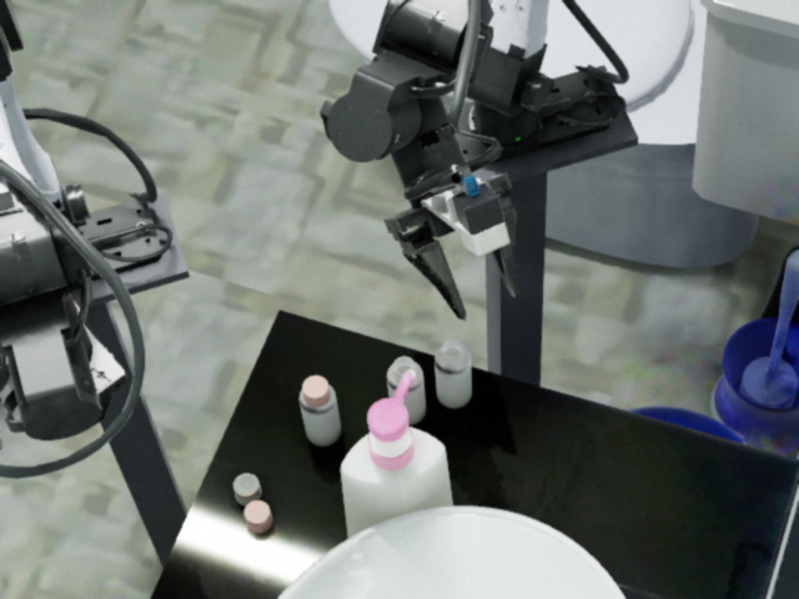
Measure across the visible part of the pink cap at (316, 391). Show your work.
Actual size ≈ 2.7 cm
Endpoints: (316, 375), (316, 406)
Apparent size = 406 − 375 = 31 px
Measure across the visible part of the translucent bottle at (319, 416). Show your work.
Actual size ≈ 3.1 cm
Endpoints: (303, 420), (338, 413)
Apparent size = √((338 − 303)² + (420 − 413)²) = 36 px
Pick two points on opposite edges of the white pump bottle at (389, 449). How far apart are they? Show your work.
Actual size ≈ 7.8 cm
Endpoints: (340, 465), (434, 436)
Apparent size = √((434 − 340)² + (465 − 436)²) = 98 px
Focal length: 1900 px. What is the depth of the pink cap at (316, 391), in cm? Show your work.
Distance = focal length × actual size ÷ apparent size = 1900 × 2.7 ÷ 31 = 165.5 cm
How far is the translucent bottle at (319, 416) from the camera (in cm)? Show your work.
Distance = focal length × actual size ÷ apparent size = 1900 × 3.1 ÷ 36 = 163.6 cm
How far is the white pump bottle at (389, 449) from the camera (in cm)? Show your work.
Distance = focal length × actual size ÷ apparent size = 1900 × 7.8 ÷ 98 = 151.2 cm
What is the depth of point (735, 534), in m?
1.663
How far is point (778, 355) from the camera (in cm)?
241.7
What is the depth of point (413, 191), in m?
1.533
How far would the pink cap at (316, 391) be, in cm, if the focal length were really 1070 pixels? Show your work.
Distance = focal length × actual size ÷ apparent size = 1070 × 2.7 ÷ 31 = 93.2 cm
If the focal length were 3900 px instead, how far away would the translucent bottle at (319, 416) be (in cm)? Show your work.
Distance = focal length × actual size ÷ apparent size = 3900 × 3.1 ÷ 36 = 335.8 cm
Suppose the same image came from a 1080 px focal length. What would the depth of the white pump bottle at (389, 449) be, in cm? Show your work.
Distance = focal length × actual size ÷ apparent size = 1080 × 7.8 ÷ 98 = 86.0 cm
